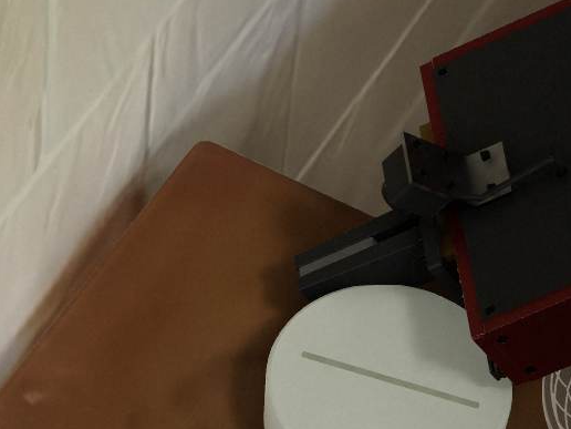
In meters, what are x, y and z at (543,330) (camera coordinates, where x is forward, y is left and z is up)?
(1.348, -0.105, -0.047)

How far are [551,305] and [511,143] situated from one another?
3.40 inches

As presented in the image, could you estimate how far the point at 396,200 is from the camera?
137.2cm

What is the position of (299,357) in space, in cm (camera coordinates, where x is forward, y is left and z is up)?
(139.1, -0.6, -6.0)

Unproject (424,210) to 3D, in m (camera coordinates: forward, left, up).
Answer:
(1.379, -0.058, 0.002)

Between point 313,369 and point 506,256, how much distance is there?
0.096m

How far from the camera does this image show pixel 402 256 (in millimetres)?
1404

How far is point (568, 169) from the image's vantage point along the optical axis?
4.486ft

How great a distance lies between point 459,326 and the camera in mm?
1407

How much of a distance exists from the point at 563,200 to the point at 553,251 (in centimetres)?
2.4

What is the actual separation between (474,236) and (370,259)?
0.177 ft

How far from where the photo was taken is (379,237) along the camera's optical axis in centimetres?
141.4

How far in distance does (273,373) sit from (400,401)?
0.178ft

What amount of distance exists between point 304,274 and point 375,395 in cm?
7.0

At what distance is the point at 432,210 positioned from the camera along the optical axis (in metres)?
1.380

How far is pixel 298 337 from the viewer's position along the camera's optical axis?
1.397 meters

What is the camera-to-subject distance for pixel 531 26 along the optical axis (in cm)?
141.8

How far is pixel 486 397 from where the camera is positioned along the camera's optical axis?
1384 millimetres
